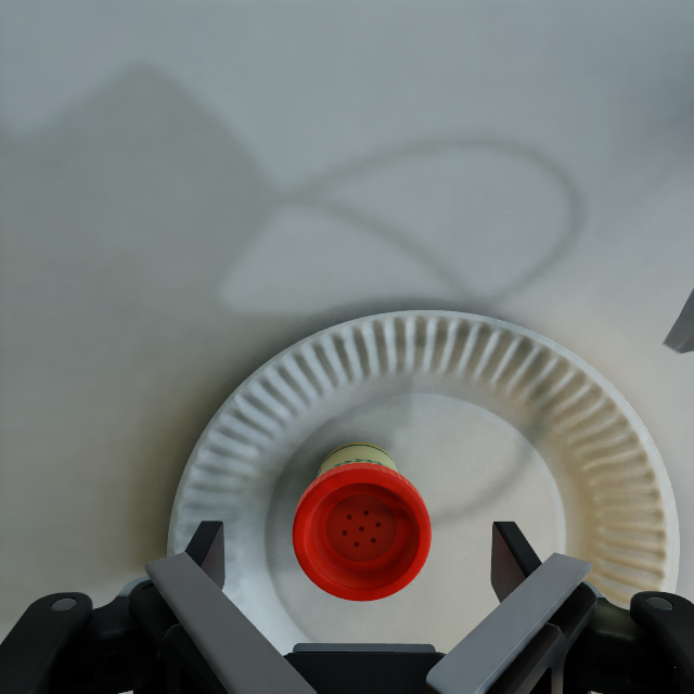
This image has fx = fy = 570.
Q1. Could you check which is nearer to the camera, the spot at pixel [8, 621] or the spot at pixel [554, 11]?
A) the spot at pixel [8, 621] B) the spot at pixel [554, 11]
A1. B) the spot at pixel [554, 11]

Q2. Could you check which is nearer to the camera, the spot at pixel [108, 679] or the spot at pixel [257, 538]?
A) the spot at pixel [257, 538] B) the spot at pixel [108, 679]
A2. B) the spot at pixel [108, 679]

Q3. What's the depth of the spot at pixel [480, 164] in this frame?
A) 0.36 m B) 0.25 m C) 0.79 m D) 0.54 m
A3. B) 0.25 m

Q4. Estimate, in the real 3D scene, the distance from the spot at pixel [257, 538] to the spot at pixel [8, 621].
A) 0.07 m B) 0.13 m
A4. B) 0.13 m

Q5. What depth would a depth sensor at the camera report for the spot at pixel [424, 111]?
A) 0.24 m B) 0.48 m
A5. A) 0.24 m

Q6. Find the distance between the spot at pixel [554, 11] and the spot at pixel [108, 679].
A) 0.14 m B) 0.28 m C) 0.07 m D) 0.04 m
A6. B) 0.28 m

